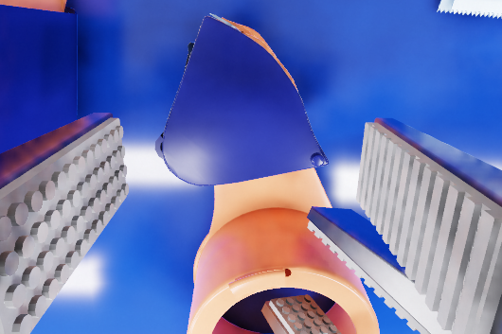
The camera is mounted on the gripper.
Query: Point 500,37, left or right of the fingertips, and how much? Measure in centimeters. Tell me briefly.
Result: Estimate: 10.6 centimeters right.
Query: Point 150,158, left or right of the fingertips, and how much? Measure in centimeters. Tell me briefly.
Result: Estimate: 4.2 centimeters left.
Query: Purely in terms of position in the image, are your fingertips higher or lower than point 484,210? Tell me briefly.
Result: The fingertips are higher in the image.
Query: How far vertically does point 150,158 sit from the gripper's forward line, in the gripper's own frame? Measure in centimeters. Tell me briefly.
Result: 2.1 centimeters down relative to the gripper axis.
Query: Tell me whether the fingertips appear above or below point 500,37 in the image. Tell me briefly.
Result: The fingertips appear below point 500,37 in the image.
